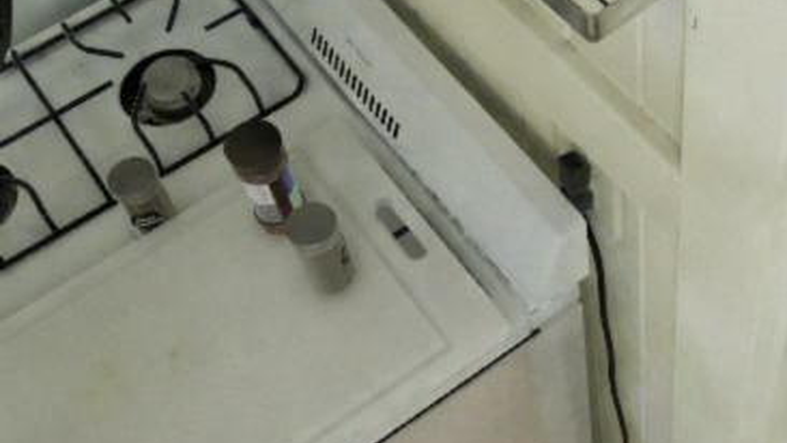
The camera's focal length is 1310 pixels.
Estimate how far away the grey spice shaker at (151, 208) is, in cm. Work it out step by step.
Real size ≈ 4.3 cm
Endpoints: (129, 220), (171, 198)
Apparent size = √((171 - 129)² + (220 - 198)²) = 47 px
Distance = focal length × real size / apparent size = 1310 × 4.3 / 47 = 119.9 cm
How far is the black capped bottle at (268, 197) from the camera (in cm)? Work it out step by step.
Real size ≈ 4.1 cm
Endpoints: (254, 204), (296, 185)
Apparent size = √((296 - 254)² + (204 - 185)²) = 46 px
Distance = focal length × real size / apparent size = 1310 × 4.1 / 46 = 116.8 cm
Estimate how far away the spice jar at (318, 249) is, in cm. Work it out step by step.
Real size ≈ 4.1 cm
Endpoints: (299, 258), (343, 238)
Apparent size = √((343 - 299)² + (258 - 238)²) = 48 px
Distance = focal length × real size / apparent size = 1310 × 4.1 / 48 = 111.9 cm
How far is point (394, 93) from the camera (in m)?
1.254
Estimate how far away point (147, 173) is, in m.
1.192
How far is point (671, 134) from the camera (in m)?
0.954
